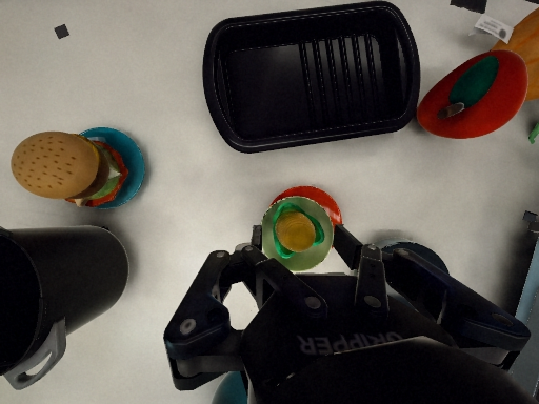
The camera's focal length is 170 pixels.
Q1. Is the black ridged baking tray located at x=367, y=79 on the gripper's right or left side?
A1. right

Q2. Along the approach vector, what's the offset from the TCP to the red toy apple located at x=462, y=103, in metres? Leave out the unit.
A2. 0.035

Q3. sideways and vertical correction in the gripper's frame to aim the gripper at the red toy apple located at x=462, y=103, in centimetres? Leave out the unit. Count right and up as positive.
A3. +17.4, +12.6

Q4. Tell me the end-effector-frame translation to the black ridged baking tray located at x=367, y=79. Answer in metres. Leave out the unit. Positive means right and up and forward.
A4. +0.108, +0.171, +0.104

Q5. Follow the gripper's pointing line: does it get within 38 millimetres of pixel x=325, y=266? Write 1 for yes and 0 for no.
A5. 0

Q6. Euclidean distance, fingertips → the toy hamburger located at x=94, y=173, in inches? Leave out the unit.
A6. 8.3

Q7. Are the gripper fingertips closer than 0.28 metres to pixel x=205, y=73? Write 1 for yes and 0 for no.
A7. 1

